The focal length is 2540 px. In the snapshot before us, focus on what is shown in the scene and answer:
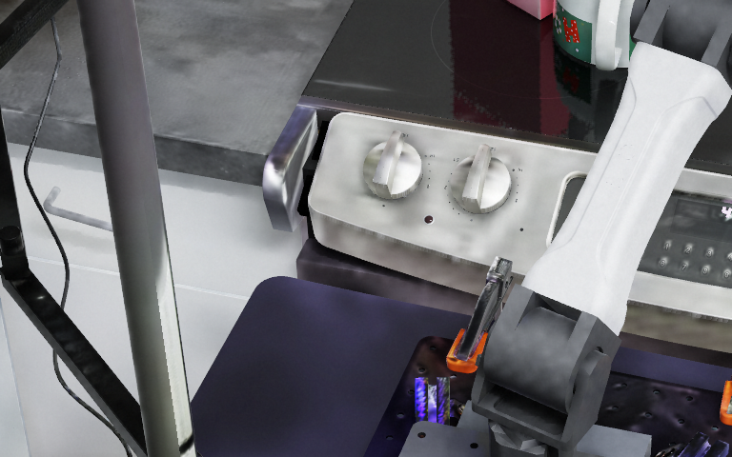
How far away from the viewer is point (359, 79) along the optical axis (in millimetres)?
2260

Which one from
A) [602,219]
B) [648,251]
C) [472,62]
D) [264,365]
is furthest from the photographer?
[472,62]

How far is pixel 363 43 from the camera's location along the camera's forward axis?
2300mm

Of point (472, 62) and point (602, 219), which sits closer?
point (602, 219)

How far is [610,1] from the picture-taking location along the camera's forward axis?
2.196 m

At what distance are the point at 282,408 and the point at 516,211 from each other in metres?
0.321

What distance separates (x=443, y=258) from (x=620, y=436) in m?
0.347

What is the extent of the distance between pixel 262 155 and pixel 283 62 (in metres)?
0.132

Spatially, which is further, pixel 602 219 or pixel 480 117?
pixel 480 117

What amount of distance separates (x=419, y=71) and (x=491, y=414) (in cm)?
56.1

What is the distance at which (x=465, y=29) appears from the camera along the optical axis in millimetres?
2308

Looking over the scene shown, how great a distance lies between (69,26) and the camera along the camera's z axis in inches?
92.67

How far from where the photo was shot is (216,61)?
230.1cm

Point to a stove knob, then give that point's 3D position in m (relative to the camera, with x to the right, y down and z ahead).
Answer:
(386, 173), at (0.017, -0.046, 2.149)

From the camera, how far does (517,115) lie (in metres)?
2.209

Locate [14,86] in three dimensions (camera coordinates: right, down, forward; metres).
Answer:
(-0.317, -0.128, 2.288)

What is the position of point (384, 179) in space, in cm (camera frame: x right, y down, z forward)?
(1.6, -4.2, 214.8)

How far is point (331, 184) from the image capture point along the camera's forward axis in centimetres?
219.5
